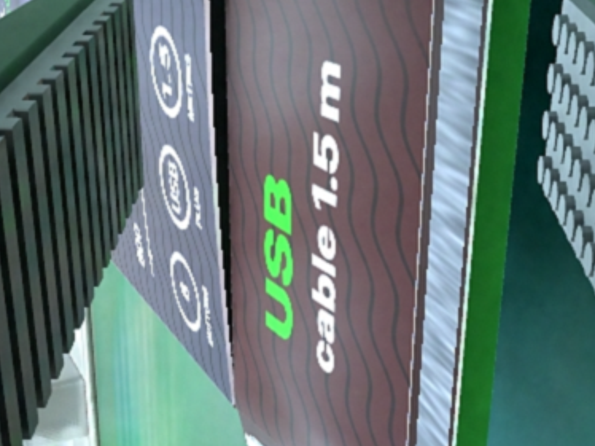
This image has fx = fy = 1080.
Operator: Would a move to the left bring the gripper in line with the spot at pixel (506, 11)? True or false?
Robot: False
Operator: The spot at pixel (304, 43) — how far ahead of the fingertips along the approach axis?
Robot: Around 1.8 in
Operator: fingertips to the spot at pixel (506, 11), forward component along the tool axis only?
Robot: Around 1.4 in
